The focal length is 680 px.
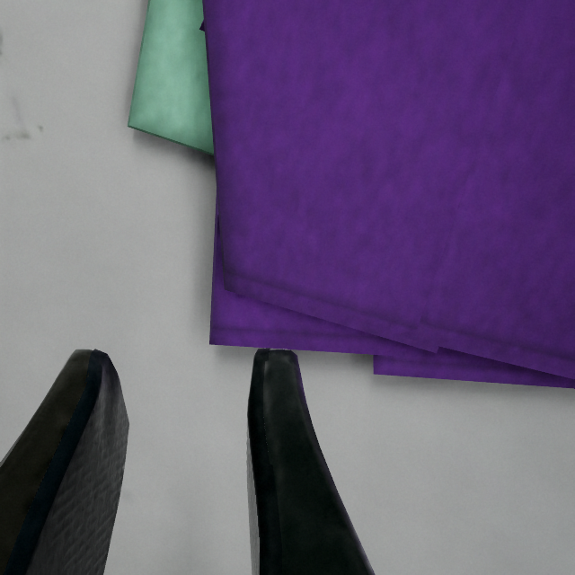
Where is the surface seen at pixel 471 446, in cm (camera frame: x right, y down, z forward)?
(5.0, 4.3, 18.4)

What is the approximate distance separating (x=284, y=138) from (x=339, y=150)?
12 mm

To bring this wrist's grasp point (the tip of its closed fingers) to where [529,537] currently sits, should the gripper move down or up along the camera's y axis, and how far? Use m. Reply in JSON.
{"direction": "down", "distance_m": 0.056}

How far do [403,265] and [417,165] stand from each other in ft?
0.074

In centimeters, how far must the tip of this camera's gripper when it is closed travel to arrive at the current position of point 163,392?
8.9

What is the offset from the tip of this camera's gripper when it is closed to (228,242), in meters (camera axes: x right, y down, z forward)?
(0.002, -0.025, 0.044)

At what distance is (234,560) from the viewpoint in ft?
0.720

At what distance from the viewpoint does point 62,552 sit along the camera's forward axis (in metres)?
0.086

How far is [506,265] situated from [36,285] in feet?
0.409

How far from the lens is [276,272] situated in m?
0.156

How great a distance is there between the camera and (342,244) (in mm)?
149

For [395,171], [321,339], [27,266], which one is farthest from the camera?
[27,266]

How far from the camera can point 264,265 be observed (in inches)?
6.14

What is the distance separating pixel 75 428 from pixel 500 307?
9.6 cm

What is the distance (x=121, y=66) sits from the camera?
0.158 meters

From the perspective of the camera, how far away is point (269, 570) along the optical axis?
0.238 ft

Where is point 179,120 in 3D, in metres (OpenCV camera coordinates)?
(-0.025, -0.038, 0.156)

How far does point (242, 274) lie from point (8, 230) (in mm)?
70

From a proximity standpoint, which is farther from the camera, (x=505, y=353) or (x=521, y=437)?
(x=521, y=437)

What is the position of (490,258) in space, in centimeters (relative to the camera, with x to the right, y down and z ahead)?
(4.3, -0.6, 14.3)

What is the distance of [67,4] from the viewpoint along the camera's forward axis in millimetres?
155

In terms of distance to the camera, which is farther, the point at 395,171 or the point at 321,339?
the point at 321,339

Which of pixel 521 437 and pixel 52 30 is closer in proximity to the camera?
pixel 52 30

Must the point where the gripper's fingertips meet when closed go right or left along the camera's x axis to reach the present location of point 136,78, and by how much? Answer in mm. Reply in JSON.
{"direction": "left", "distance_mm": 19}

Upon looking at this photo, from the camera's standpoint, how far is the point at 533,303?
0.146 meters

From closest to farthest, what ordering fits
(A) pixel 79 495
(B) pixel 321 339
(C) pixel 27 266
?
(A) pixel 79 495, (B) pixel 321 339, (C) pixel 27 266

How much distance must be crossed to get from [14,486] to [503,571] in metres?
0.164
